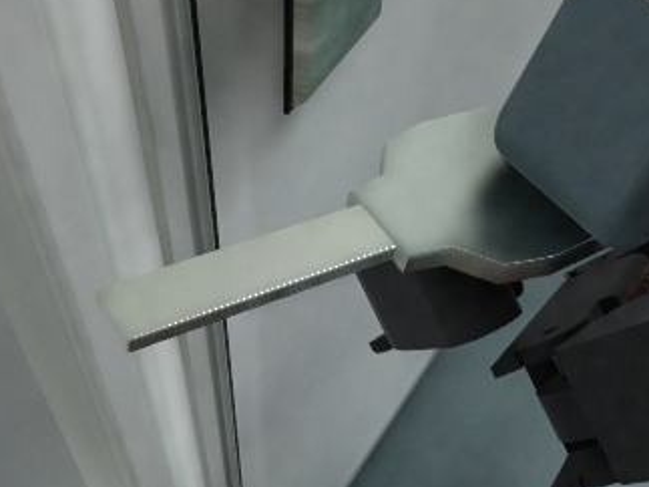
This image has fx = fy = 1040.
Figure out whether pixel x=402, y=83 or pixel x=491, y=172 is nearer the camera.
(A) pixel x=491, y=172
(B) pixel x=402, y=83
A
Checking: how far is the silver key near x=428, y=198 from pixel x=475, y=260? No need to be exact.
1 centimetre.
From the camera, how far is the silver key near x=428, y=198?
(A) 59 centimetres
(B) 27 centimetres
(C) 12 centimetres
C
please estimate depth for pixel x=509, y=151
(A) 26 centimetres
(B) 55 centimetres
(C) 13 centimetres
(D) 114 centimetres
C
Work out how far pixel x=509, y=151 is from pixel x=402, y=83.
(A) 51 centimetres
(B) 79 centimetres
A
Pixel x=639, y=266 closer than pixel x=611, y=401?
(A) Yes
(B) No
B
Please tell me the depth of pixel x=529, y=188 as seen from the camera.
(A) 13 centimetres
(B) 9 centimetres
A
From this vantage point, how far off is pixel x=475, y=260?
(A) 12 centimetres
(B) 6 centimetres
A
